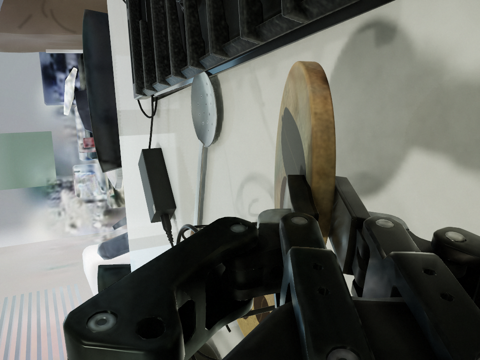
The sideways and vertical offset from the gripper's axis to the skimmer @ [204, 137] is 7 centimeters to the left and 7 centimeters down.
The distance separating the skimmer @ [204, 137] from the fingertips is 33 centimeters.
